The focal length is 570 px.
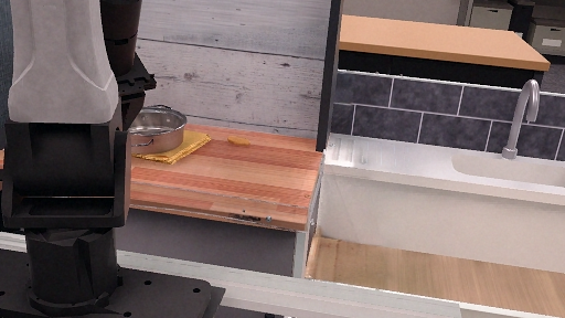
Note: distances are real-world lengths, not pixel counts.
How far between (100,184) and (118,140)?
0.034 m

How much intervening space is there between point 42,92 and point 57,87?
0.010 m

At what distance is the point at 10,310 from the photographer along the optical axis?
412mm

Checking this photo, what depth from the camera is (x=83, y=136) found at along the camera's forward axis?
0.391 meters

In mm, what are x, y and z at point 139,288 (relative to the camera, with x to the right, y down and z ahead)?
(-112, 101, 445)

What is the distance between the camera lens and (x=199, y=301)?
17.12 inches

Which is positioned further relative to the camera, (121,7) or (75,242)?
(121,7)

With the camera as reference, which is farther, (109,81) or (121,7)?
(121,7)

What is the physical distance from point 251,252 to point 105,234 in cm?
26.3

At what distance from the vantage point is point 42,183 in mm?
393

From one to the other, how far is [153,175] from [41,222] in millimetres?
290

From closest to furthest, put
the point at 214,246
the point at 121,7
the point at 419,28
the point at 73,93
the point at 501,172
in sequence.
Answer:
the point at 73,93 < the point at 121,7 < the point at 214,246 < the point at 501,172 < the point at 419,28

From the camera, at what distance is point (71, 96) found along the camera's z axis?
37.1 cm

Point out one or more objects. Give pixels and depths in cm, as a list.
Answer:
- yellow cloth (192, 144): 75.8 cm

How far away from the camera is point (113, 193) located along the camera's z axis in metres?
0.409

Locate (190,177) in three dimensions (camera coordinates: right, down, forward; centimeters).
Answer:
(-11.1, 2.2, 68.4)

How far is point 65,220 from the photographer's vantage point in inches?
15.56

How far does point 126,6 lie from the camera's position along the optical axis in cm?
58.6
